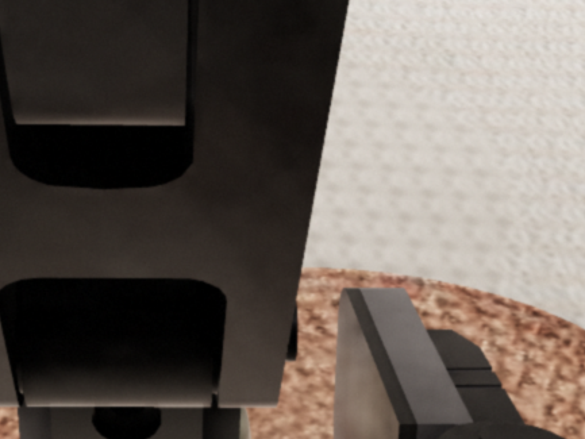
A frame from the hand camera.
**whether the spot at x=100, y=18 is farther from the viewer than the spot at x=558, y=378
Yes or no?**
no

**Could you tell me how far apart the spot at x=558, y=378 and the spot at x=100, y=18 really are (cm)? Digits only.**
23.3

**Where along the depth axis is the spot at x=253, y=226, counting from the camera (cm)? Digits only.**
8.3

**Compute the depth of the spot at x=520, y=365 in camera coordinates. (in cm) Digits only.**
29.0

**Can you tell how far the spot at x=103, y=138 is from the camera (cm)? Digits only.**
8.0

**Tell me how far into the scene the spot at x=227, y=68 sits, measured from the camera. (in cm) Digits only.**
6.9

